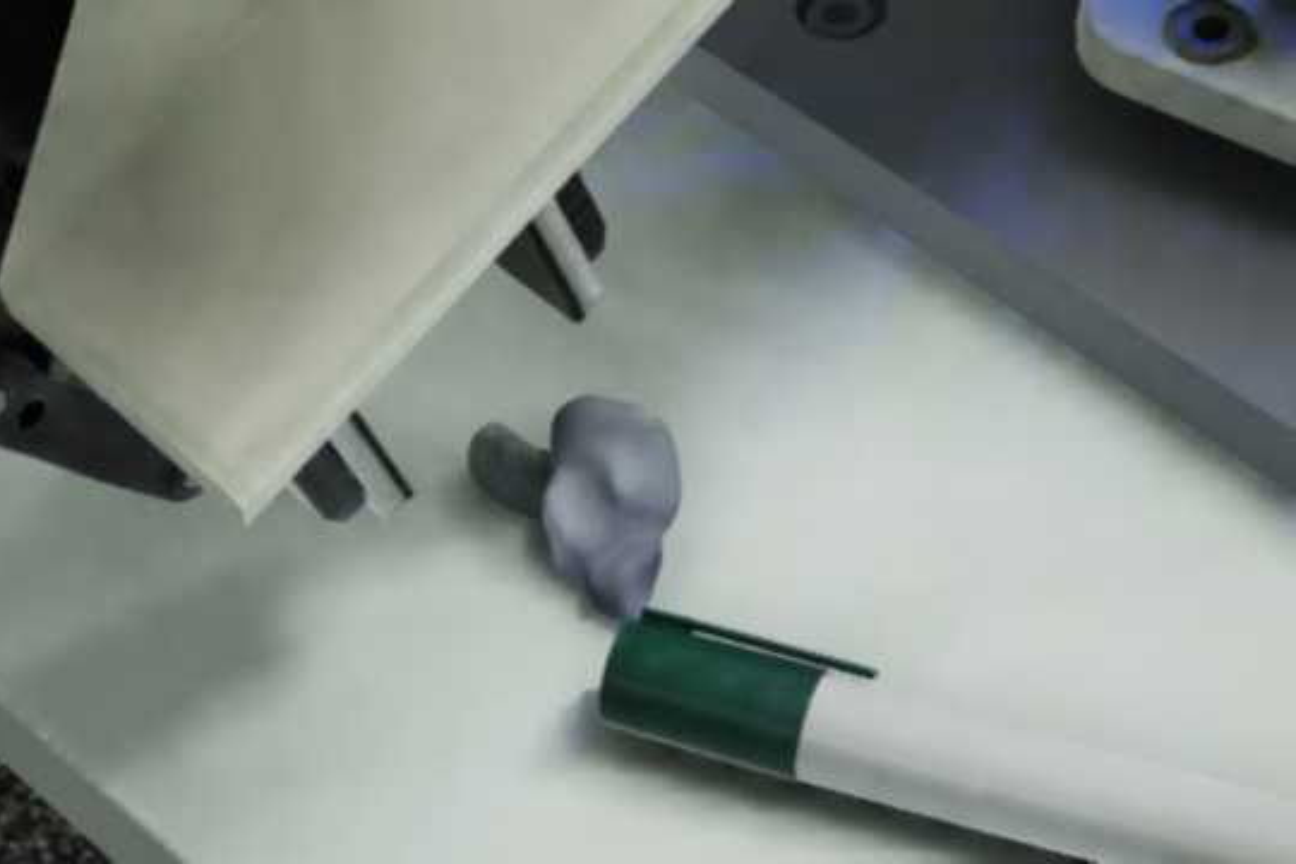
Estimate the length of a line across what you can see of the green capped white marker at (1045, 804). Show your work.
True size ≈ 1.7 cm
Endpoints: (1034, 844), (1064, 739)
Apparent size = √((1064 - 1034)² + (844 - 739)²) = 109 px
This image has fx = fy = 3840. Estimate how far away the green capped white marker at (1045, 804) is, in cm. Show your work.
Distance = focal length · true size / apparent size = 3840 · 1.7 / 109 = 59.9 cm
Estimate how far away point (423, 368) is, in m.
0.684
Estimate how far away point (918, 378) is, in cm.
67.4
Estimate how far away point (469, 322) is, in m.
0.691
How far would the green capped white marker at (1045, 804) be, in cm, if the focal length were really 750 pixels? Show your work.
Distance = focal length · true size / apparent size = 750 · 1.7 / 109 = 11.7 cm
